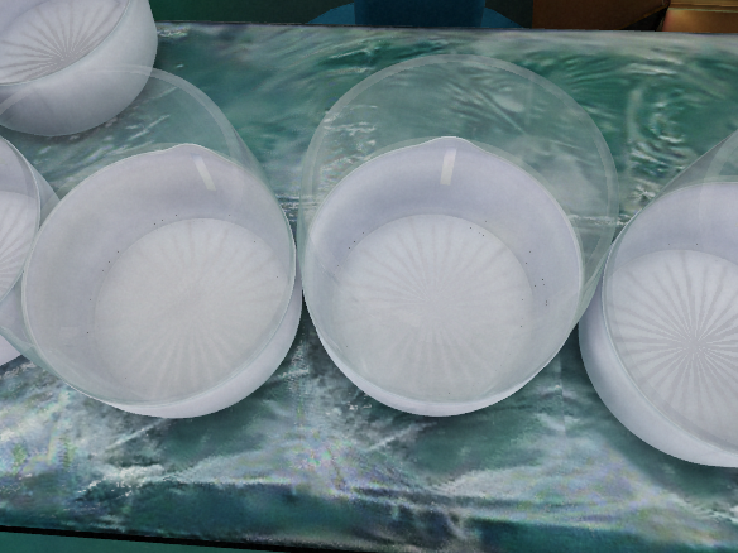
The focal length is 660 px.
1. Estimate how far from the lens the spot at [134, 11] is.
0.469 meters
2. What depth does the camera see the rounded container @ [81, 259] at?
0.378 meters
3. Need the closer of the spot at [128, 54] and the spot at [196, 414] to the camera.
the spot at [196, 414]
